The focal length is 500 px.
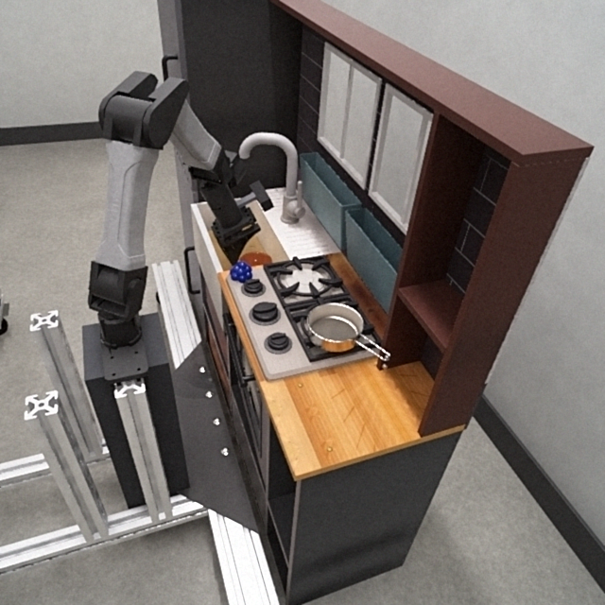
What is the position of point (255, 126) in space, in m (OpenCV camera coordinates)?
(-0.119, -0.448, 1.263)

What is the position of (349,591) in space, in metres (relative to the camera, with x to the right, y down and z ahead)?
(0.107, 0.663, 1.141)

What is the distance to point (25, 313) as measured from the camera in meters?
1.78

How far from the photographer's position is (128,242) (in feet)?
2.59

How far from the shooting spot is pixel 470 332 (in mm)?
649

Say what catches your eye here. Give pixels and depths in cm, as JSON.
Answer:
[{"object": "blue fruit", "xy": [244, 273], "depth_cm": 103.9}, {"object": "tap spout", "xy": [293, 165], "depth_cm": 116.8}, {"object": "knob", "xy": [277, 344], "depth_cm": 89.3}]

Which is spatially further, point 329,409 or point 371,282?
point 371,282

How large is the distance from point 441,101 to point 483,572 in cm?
110.2

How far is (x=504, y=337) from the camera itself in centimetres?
68.7

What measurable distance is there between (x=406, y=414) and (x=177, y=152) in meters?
1.08

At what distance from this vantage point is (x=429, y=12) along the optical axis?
1402 mm

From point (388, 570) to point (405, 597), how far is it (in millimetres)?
64

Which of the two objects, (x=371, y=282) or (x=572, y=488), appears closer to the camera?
(x=371, y=282)

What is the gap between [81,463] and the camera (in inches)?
37.07

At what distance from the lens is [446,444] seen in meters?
0.85

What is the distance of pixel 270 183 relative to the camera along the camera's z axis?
1383mm

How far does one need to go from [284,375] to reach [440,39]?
3.547 ft

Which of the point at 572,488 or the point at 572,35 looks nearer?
the point at 572,35
